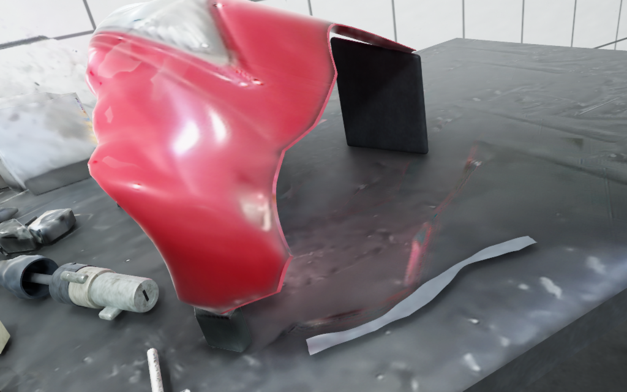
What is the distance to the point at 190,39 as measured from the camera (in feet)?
0.970

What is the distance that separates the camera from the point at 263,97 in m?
0.295

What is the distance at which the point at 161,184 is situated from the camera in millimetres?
240

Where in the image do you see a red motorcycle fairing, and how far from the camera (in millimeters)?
(247, 75), 295 millimeters

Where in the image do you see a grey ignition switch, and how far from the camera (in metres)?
[81, 280], 0.338 metres

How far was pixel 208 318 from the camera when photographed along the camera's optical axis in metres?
0.273

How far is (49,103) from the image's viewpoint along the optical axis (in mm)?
638

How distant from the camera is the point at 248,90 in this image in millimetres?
293

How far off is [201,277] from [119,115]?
12.0 cm

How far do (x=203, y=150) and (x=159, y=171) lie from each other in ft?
0.103

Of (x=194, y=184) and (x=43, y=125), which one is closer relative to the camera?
(x=194, y=184)

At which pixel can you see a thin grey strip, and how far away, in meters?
[417,299], 0.291 meters

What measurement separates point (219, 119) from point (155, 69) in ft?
0.200

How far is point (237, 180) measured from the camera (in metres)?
0.248

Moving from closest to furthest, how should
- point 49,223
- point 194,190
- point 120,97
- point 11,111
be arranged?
point 194,190, point 120,97, point 49,223, point 11,111

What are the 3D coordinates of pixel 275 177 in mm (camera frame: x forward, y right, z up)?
(252, -23, 11)

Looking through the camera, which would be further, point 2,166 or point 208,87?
point 2,166

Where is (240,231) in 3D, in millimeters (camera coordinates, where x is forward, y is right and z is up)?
(237, -41, -20)

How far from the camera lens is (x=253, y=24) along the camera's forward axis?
30.9 centimetres

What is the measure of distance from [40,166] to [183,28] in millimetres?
479
